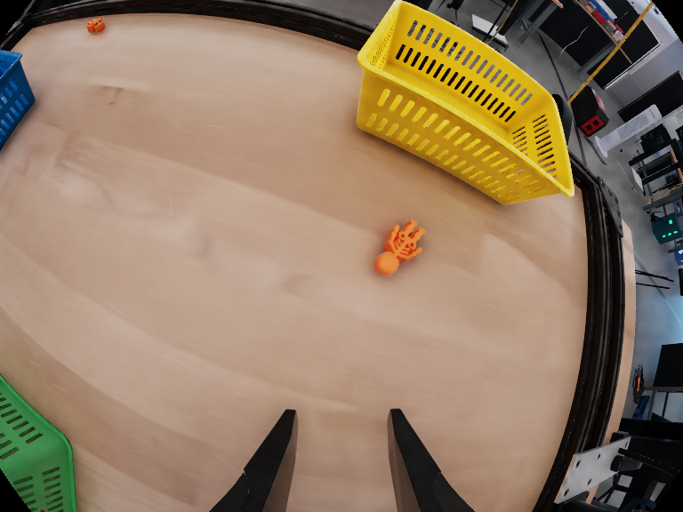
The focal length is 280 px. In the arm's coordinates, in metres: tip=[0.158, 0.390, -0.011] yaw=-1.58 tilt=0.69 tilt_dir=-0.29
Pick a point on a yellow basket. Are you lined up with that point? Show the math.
Yellow basket: at (427, 107)
Where the gripper would land, going straight down: (326, 396)
Gap right in the picture ≈ 0.042 m
Gap up in the picture ≈ 0.142 m
Picture right, in the arm's axes = (cos(yaw), sin(yaw)) = (cos(-1.58), sin(-1.58)) = (-0.009, -1.000)
Picture up, in the arm's axes = (-sin(yaw), cos(yaw)) = (1.000, -0.009)
Move = gap right × picture right + gap up × picture up = 0.042 × (-0.009, -1.000) + 0.142 × (1.000, -0.009) = (0.142, -0.043) m
New position = tip + move = (0.158, 0.390) + (0.142, -0.043) = (0.300, 0.347) m
Distance to move = √(0.142² + (-0.043)²) = 0.148 m
Lined up (within 0.02 m)? 0.148 ≥ 0.02, so no
